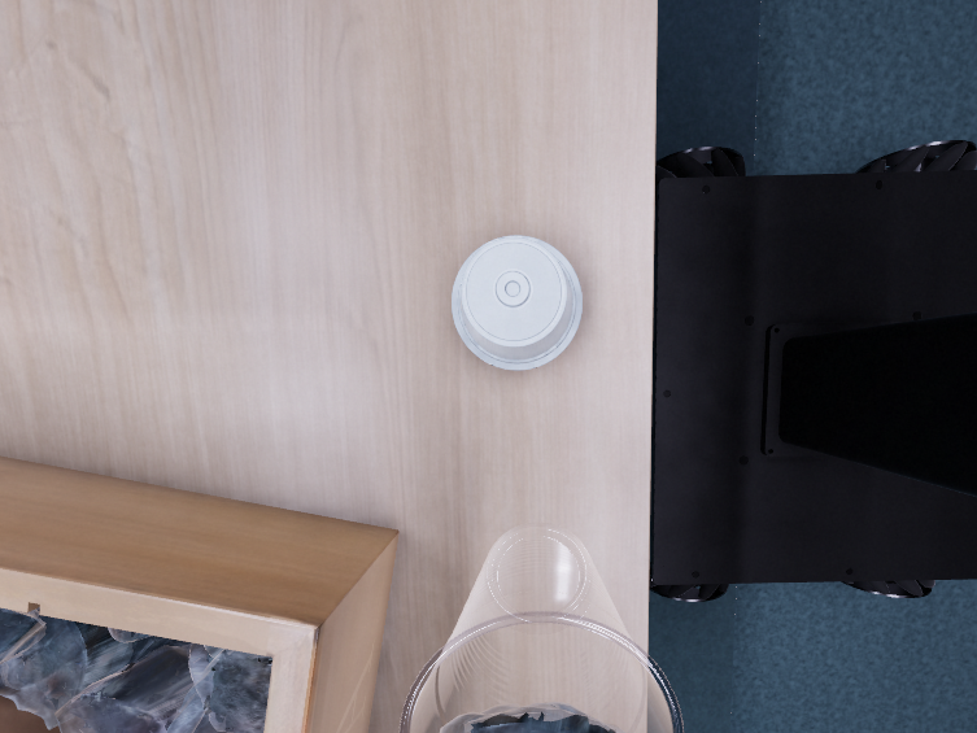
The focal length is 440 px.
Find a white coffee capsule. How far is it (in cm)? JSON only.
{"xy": [505, 293], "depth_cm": 14.7}
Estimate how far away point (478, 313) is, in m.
0.154
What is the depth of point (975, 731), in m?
0.946
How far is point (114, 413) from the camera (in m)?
0.190
